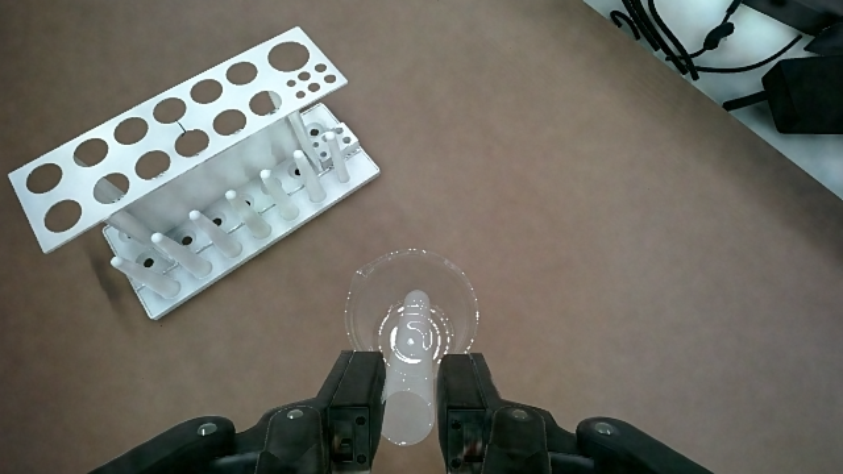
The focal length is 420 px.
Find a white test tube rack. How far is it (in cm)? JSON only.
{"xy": [215, 252], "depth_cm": 35.9}
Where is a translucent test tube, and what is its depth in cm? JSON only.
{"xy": [410, 389], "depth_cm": 12.8}
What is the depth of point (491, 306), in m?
0.346
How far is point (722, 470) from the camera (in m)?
0.301
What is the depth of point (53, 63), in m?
0.445
